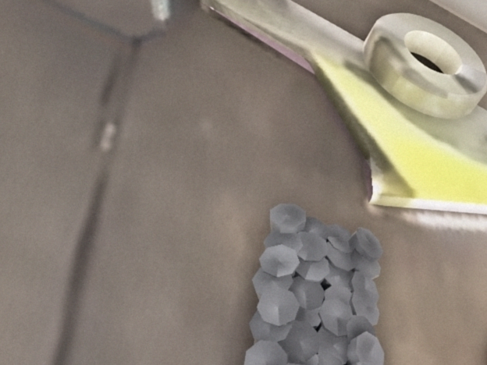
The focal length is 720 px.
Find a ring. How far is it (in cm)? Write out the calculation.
Pixel: (442, 90)
Opposite edges: (369, 32), (480, 98)
Apparent size = sqrt((480 - 369)^2 + (98 - 32)^2) = 129 px
Real size ≈ 2.7 cm
Distance = focal length * real size / apparent size = 720 * 2.7 / 129 = 15.1 cm
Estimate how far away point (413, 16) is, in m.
0.162
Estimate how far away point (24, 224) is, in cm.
10.4
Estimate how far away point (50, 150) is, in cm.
11.3
